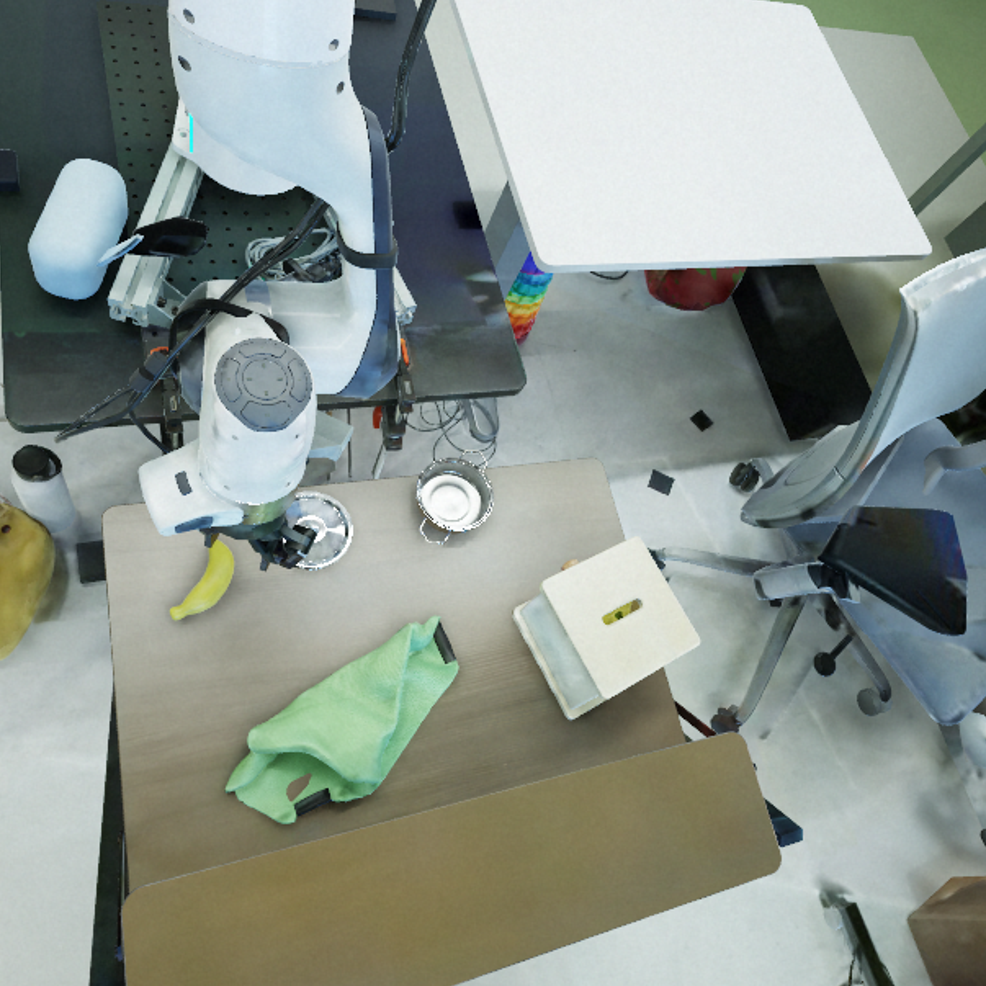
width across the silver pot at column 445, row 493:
0.100 metres
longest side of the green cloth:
0.267 metres
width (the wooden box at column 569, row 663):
0.184 metres
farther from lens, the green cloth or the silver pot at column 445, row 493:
the silver pot
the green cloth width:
0.125 metres
